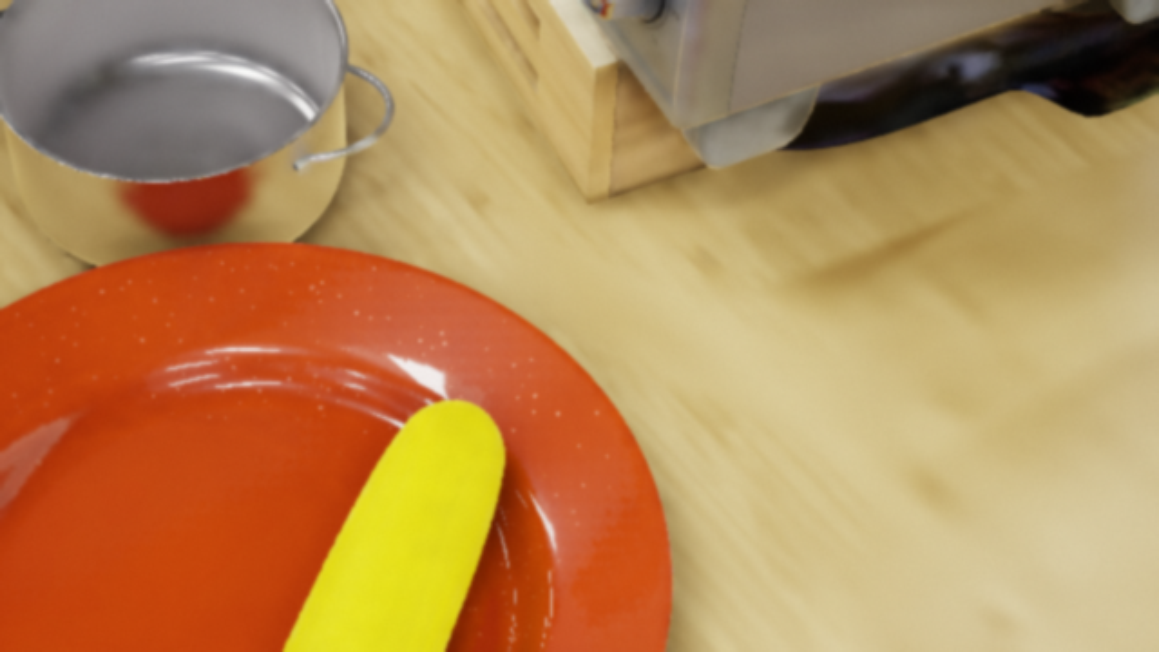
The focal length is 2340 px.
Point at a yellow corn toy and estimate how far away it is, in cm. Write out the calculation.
Position in the image: (450, 495)
Edges: (349, 514), (474, 573)
Apparent span = √((474 - 349)² + (573 - 514)²) = 138 px
Actual span ≈ 4.1 cm
Depth = focal length · actual span / apparent span = 2340 · 4.1 / 138 = 69.5 cm
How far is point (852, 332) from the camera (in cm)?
79.2
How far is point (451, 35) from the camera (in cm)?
88.0
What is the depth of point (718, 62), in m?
0.727
